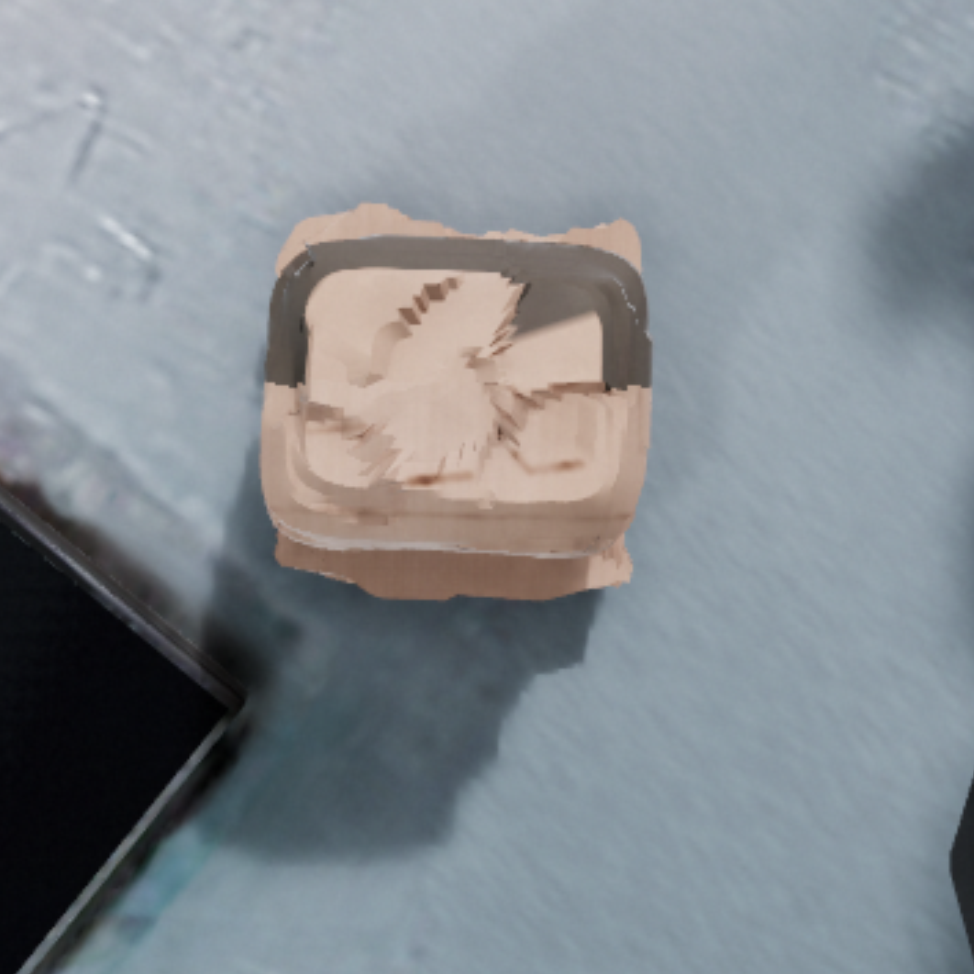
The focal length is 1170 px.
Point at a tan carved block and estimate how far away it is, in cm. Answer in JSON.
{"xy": [485, 444], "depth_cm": 15.7}
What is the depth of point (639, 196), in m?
0.246
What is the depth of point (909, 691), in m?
0.240
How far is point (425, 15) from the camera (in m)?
0.248
